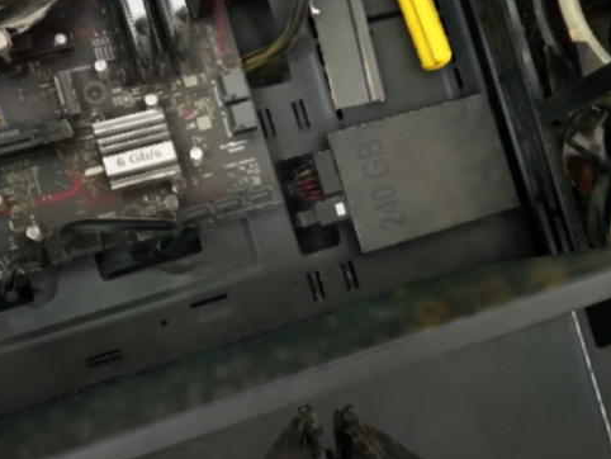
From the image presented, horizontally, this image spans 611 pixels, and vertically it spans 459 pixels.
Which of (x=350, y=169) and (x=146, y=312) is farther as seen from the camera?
(x=350, y=169)

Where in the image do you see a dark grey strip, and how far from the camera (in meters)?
(350, 69), 0.345 meters

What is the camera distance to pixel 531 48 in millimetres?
390

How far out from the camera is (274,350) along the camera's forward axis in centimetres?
21.4

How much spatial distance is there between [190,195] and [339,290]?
9.6cm

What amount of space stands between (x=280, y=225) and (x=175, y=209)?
5.8 centimetres

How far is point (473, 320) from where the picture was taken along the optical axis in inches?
6.17

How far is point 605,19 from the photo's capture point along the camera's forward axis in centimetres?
36.9

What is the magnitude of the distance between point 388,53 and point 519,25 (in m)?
0.08

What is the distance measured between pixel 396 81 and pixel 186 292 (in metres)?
0.17

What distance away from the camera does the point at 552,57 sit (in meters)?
0.36

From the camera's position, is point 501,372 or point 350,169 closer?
point 501,372

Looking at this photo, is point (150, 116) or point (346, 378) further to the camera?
point (150, 116)

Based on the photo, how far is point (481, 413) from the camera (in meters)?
0.15

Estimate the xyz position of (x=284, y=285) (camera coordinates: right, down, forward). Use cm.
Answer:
(-1.2, 3.1, 32.3)

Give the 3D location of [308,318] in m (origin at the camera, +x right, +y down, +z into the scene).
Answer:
(0.002, 0.048, 0.314)

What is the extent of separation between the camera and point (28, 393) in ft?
0.94

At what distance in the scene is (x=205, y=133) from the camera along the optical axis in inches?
12.53
